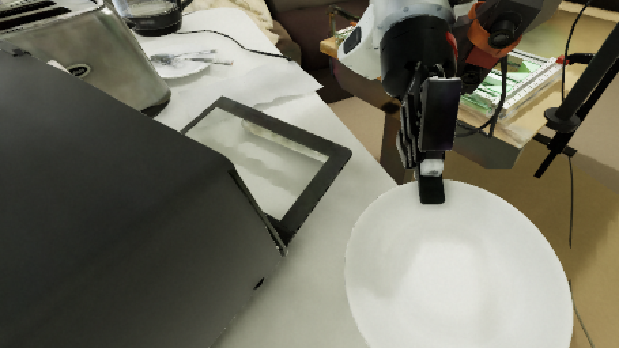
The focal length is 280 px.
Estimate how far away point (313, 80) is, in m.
0.644
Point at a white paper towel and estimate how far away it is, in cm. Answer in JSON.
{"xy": [257, 84], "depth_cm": 63.1}
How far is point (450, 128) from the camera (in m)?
0.231
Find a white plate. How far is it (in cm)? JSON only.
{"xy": [499, 340], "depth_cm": 20.2}
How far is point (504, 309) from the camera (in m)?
0.215
